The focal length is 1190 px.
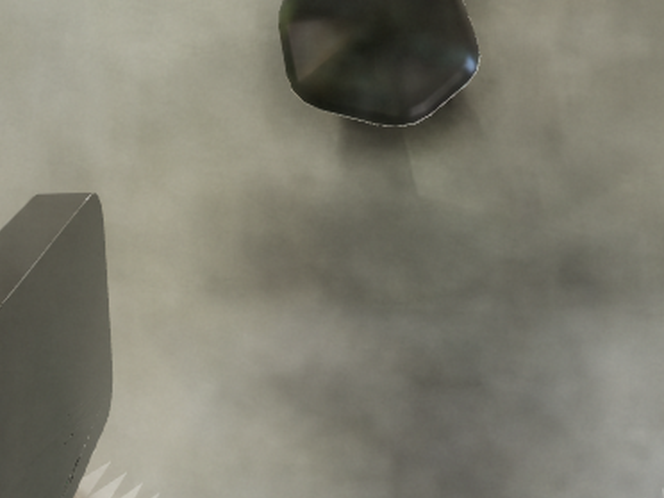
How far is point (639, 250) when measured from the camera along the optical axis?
15.8cm

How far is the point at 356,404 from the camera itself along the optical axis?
0.16 meters

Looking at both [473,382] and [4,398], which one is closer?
[4,398]

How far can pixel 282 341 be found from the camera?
6.41 inches

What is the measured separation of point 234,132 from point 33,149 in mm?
29

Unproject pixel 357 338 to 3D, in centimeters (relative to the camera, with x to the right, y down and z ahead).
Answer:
(0.4, 1.2, 16.2)

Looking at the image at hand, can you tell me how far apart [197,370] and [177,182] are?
0.03 meters

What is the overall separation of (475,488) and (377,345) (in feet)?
0.08

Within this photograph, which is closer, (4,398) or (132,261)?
(4,398)

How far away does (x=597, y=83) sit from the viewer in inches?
6.22

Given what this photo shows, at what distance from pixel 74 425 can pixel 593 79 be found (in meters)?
0.09

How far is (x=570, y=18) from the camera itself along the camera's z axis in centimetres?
15.8

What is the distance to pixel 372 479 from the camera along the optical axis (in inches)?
6.42

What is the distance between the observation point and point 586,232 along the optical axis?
0.521ft

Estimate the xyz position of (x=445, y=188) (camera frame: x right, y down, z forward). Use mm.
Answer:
(15, -8, 160)

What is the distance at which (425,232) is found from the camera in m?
0.16

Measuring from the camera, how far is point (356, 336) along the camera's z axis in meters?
0.16

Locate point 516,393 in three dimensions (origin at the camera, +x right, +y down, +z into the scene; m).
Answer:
(0.025, 0.019, 0.161)

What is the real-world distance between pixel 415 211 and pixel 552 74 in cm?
2.6

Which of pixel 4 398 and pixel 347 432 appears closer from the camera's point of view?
pixel 4 398
